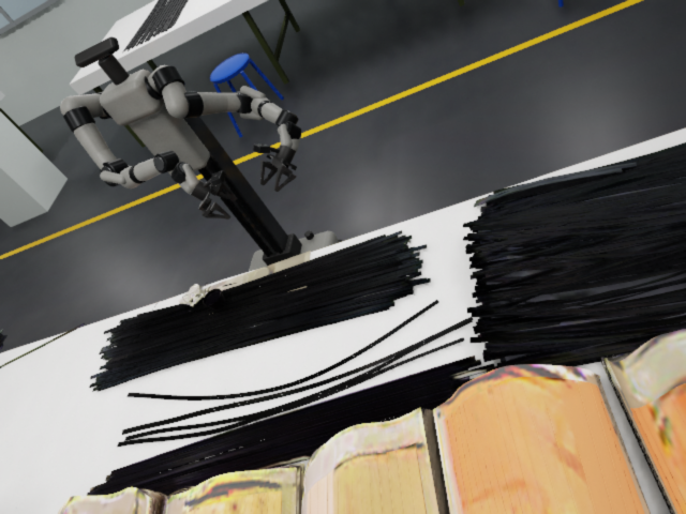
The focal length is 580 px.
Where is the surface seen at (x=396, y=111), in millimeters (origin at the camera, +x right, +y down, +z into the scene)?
(333, -912, 3658)

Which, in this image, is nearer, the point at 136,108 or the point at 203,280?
the point at 136,108

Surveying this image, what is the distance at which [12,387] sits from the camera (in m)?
2.030

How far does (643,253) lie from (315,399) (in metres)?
0.781

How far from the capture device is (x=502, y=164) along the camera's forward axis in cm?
286.6

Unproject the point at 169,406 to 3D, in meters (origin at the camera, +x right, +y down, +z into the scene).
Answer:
(-0.475, 0.411, 1.599)

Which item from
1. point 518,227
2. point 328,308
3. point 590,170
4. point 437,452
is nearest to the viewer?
point 437,452

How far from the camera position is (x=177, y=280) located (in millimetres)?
3497

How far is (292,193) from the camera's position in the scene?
356.9 cm

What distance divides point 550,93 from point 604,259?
214.1cm

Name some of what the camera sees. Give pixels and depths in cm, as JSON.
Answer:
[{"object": "black strap", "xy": [232, 426], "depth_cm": 144.2}]

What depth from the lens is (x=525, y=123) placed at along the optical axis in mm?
2996

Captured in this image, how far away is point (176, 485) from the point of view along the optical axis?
139.2cm

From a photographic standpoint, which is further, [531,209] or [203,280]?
[203,280]

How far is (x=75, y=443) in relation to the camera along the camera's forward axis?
167.3cm

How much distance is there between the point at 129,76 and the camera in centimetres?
203.4

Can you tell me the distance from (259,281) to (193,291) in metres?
0.245

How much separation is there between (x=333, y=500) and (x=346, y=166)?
2.600 m
